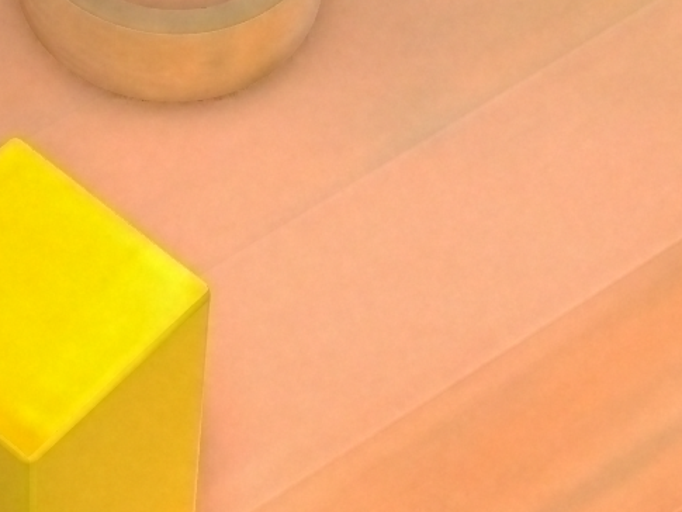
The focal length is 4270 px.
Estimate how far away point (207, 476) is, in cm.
51.6
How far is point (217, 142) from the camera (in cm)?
54.0
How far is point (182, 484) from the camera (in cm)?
49.1
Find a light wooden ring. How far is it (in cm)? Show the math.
Location: (286, 2)
Edges: (21, 9), (317, 9)
Size in the image = 317 - 21 = 296 px
Physical size ≈ 3.8 cm
Distance from the camera = focal length · physical size / size in the image = 4270 · 3.8 / 296 = 54.8 cm
